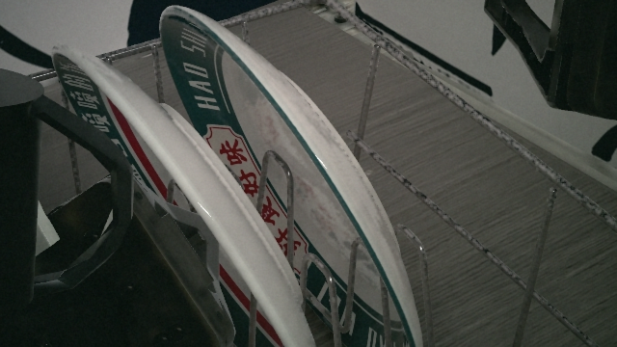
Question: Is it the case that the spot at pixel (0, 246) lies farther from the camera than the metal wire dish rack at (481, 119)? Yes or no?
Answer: no

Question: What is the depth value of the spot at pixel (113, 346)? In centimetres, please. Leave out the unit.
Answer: 53.5

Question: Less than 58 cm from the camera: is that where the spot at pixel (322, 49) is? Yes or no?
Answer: no

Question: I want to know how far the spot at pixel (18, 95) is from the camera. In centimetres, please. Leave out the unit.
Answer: 45.0

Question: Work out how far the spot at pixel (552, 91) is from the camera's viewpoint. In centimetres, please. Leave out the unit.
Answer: 53.6

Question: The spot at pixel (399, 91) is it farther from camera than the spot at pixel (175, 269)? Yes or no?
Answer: yes

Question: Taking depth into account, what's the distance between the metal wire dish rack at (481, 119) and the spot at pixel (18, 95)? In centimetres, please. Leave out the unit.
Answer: 39.0

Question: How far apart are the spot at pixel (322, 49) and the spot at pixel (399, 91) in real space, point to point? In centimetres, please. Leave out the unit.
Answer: 6.9

